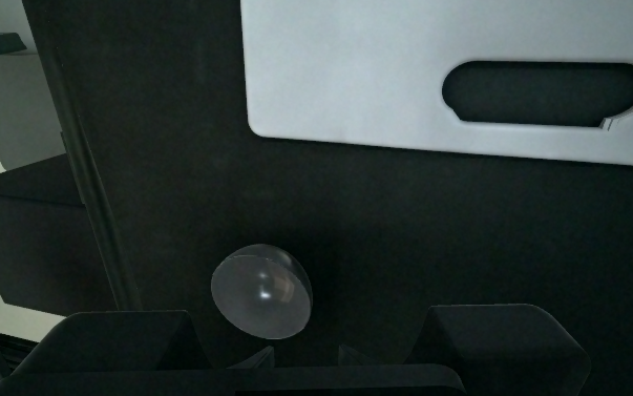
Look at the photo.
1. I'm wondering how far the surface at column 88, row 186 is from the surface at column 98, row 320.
roughly 223 millimeters
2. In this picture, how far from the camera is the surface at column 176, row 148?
roughly 198 millimeters
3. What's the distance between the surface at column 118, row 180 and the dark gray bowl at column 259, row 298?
roughly 126 millimeters
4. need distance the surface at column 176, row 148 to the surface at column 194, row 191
roughly 29 millimeters
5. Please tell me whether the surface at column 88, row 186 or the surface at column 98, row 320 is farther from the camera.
the surface at column 88, row 186
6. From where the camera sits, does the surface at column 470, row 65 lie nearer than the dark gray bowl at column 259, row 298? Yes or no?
yes
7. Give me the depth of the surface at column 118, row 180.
roughly 219 millimeters
